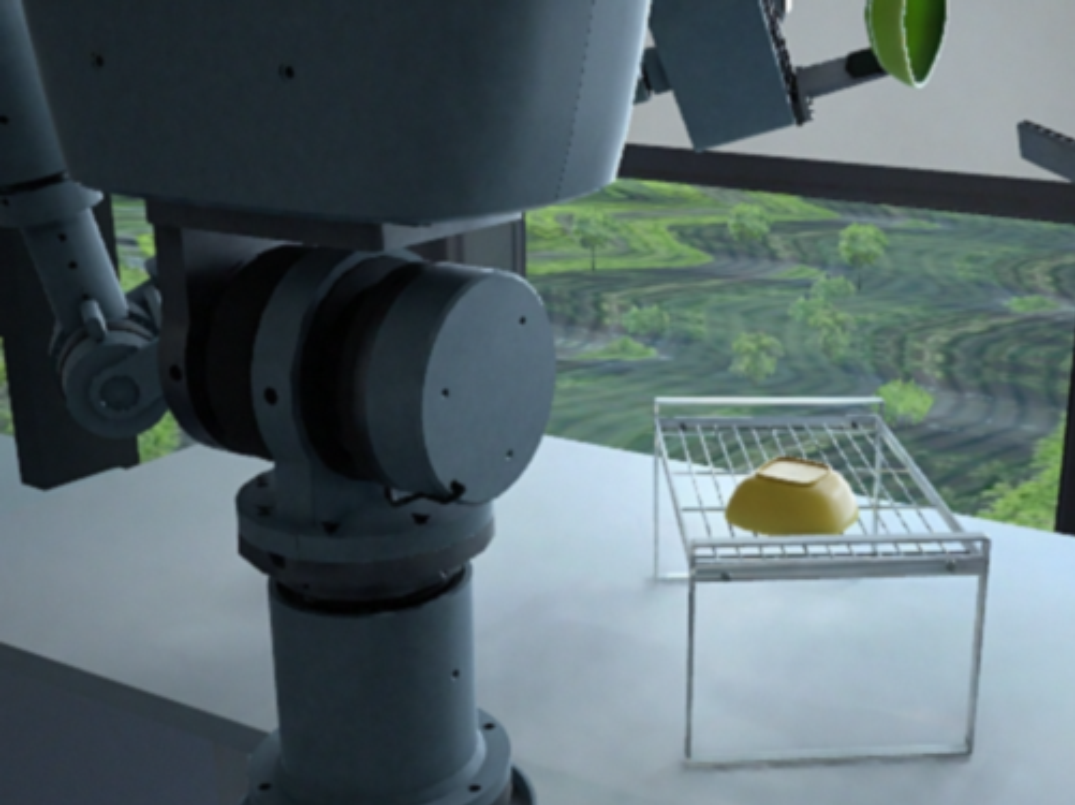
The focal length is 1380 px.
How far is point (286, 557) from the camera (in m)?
0.63
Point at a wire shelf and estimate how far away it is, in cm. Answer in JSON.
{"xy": [906, 567], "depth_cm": 96.3}
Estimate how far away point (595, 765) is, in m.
0.99
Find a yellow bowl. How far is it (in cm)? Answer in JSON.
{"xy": [784, 499], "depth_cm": 100.5}
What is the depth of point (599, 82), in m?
0.58
